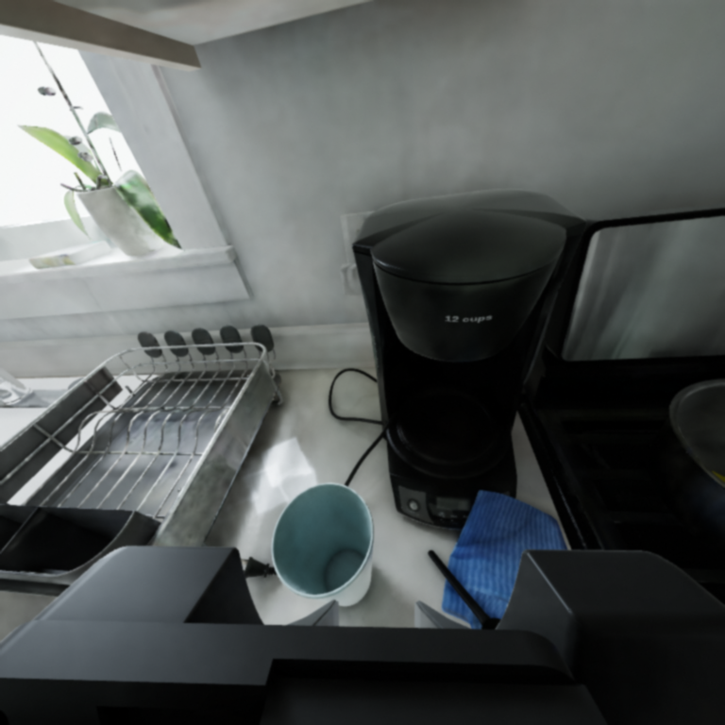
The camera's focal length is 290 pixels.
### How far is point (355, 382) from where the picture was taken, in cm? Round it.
58 cm

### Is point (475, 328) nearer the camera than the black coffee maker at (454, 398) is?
Yep

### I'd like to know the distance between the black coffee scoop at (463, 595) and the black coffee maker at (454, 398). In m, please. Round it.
0.24 m

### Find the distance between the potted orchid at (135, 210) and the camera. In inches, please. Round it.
18 in

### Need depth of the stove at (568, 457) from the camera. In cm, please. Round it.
37 cm

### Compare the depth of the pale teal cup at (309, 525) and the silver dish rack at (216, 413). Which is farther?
The silver dish rack

